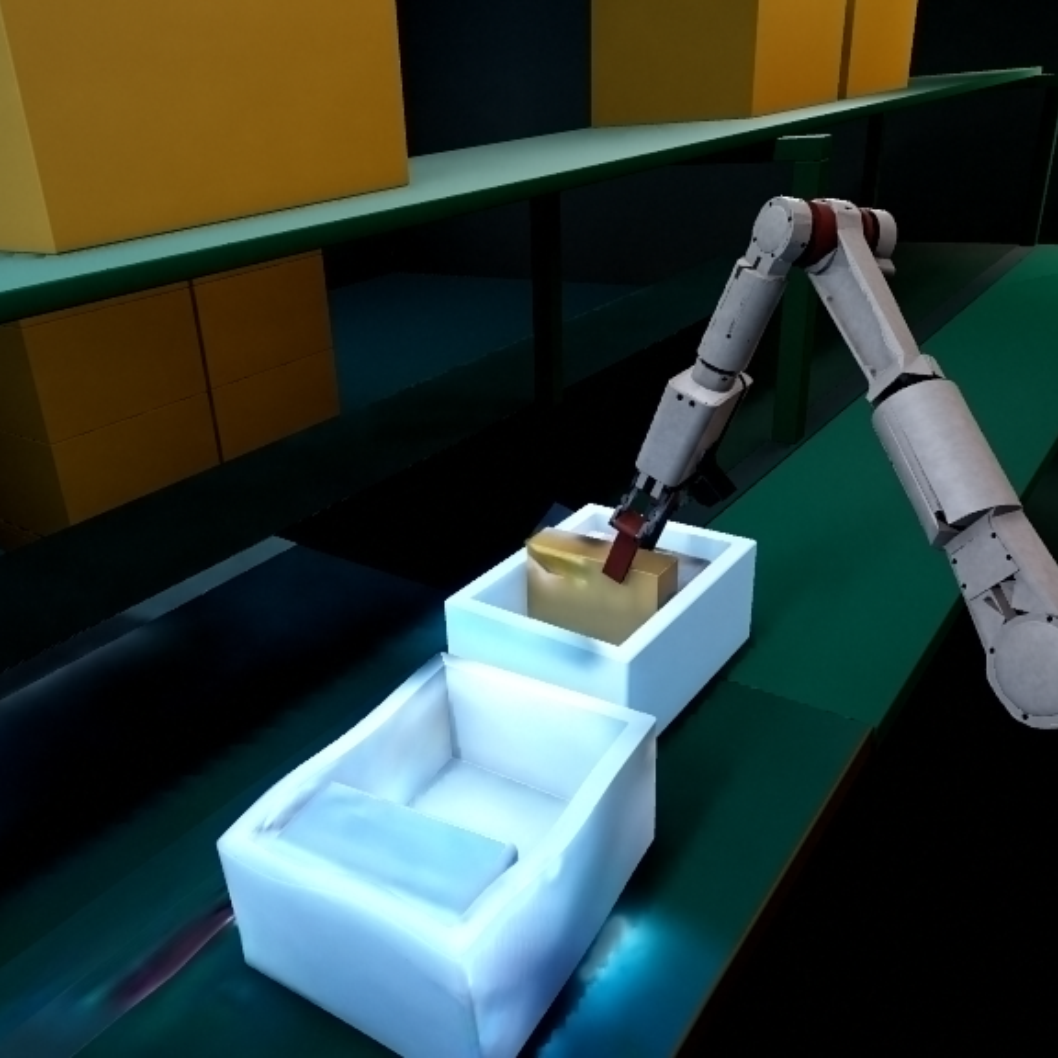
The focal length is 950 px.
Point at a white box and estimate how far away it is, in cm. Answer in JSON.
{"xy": [509, 748], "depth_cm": 77.8}
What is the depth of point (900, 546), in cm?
113.7
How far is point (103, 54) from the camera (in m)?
0.682
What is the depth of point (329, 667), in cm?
100.7
